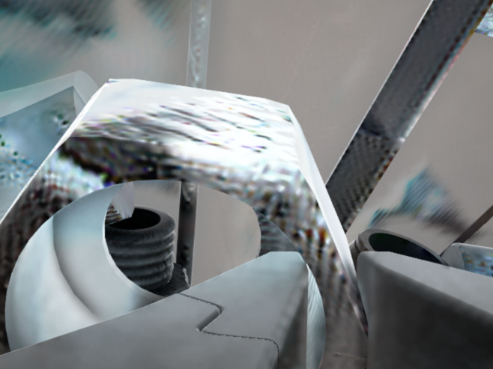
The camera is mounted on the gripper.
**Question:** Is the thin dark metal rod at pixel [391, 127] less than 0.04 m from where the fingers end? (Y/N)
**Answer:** N

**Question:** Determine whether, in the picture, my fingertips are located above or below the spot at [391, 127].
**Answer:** below

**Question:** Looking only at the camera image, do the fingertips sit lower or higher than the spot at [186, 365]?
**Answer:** higher

